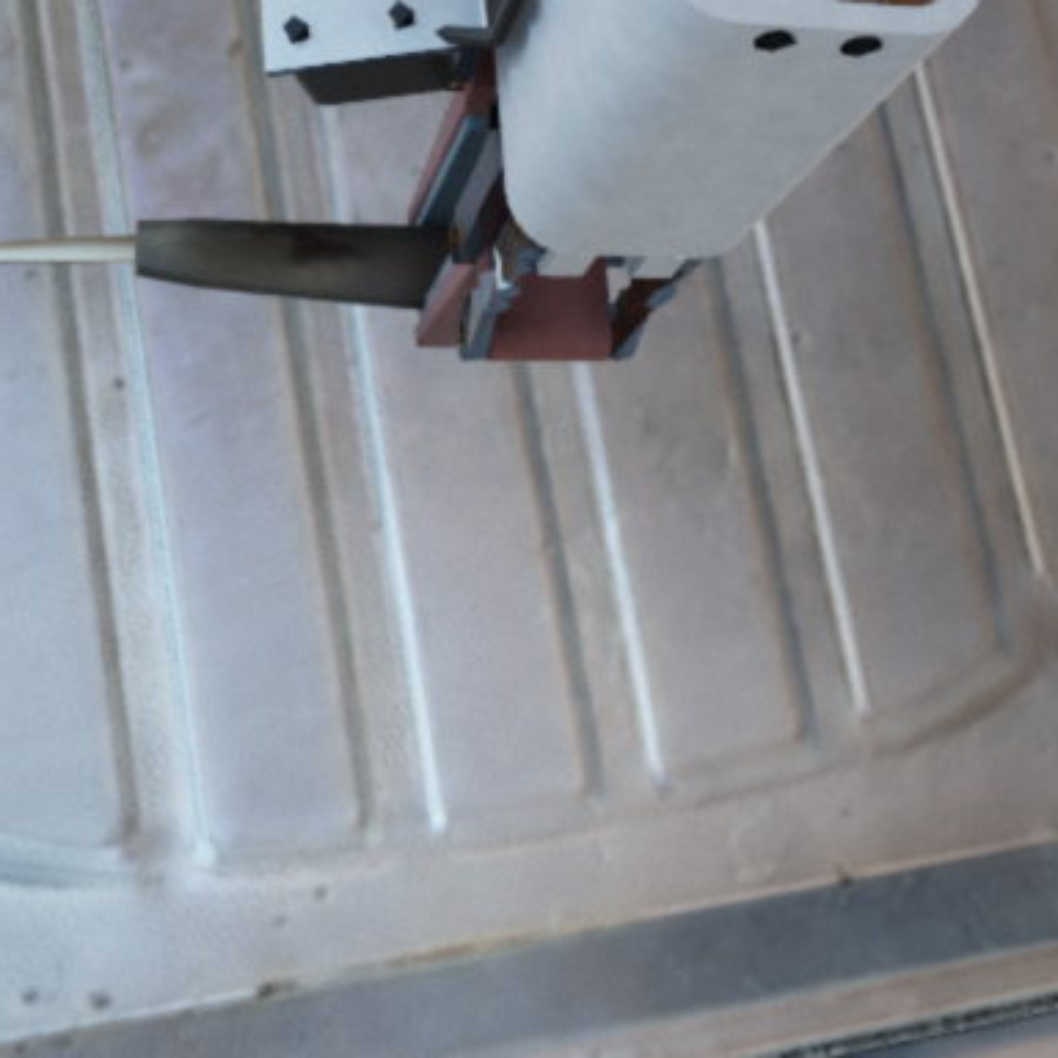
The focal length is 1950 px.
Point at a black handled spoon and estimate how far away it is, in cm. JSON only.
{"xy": [210, 252], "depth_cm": 39.2}
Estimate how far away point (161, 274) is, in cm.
38.9
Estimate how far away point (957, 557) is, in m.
0.493
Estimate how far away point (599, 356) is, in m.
0.355
